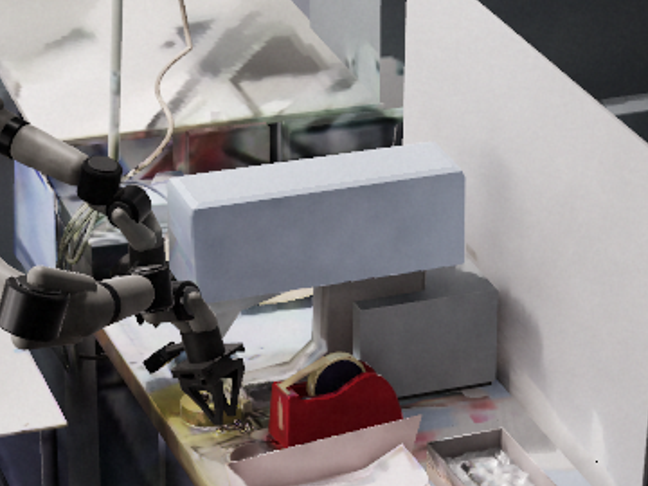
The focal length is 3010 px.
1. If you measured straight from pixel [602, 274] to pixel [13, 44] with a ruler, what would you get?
Around 1.75 m.
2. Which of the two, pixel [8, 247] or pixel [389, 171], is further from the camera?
Pixel [8, 247].
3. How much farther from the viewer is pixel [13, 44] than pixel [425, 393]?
Around 1.02 m.
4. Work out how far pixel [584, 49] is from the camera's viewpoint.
Around 5.51 m.
